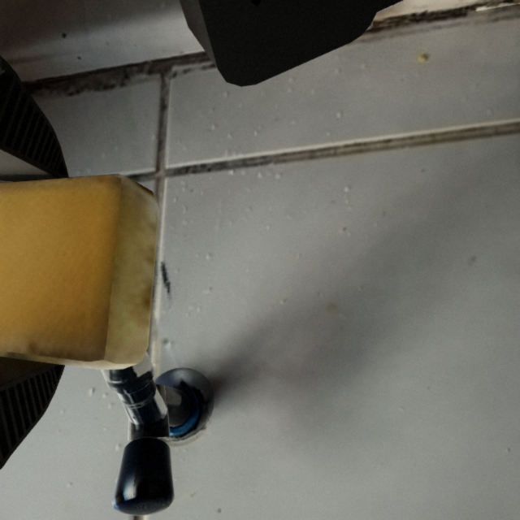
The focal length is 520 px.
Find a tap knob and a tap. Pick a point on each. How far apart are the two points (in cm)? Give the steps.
Tap knob: pixel (139, 468), depth ≈ 24.9 cm
Tap: pixel (149, 400), depth ≈ 26.5 cm
Offset across the image ≈ 2.8 cm
Depth offset = 26.5 - 24.9 = 1.6 cm
Total distance = √(offset across the image² + depth offset²) = √(2.8² + 1.6²) = 3.2 cm
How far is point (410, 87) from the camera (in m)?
0.364
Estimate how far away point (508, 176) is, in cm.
32.7
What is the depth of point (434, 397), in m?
0.295
